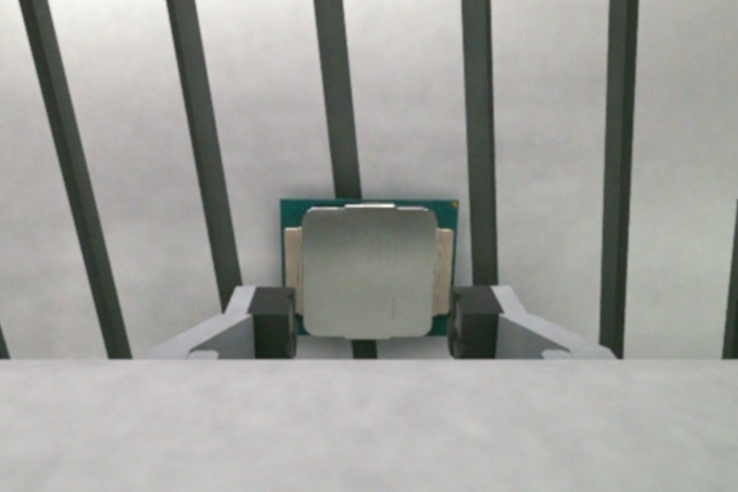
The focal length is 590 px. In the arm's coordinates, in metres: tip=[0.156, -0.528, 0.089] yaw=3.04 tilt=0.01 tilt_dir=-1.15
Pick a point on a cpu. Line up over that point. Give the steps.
Cpu: at (408, 271)
Spot straight below the gripper: (369, 267)
Offset right in the picture ≈ 0.011 m
Offset up in the picture ≈ -0.002 m
Picture right, in the arm's axes = (cos(yaw), sin(yaw)) = (cos(3.04), sin(3.04)) = (-0.995, 0.101)
Picture up, in the arm's axes = (-sin(yaw), cos(yaw)) = (-0.101, -0.995)
Move = offset right × picture right + offset up × picture up = 0.011 × (-0.995, 0.101) + (-0.002) × (-0.101, -0.995) = (-0.011, 0.003) m
New position = tip + move = (0.156, -0.528) + (-0.011, 0.003) = (0.145, -0.525) m
Length of the move = √((-0.011)² + 0.003²) = 0.011 m
Lined up already (within 0.02 m)? 0.011 < 0.02, so yes
